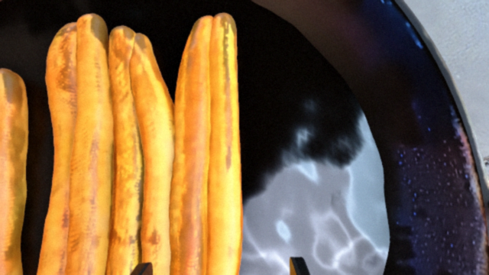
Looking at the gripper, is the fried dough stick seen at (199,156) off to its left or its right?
left
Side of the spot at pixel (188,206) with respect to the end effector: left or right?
left
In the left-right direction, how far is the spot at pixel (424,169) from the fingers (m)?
right 0.169 metres
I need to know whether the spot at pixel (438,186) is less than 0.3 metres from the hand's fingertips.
yes
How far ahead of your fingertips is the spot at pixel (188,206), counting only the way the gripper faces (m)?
0.080 metres
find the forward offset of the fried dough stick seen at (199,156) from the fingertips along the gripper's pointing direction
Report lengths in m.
0.089 metres
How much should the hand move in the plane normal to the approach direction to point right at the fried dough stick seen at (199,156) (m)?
left 0.027 metres, then up 0.053 metres
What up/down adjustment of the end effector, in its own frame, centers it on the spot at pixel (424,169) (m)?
up 0.041 metres
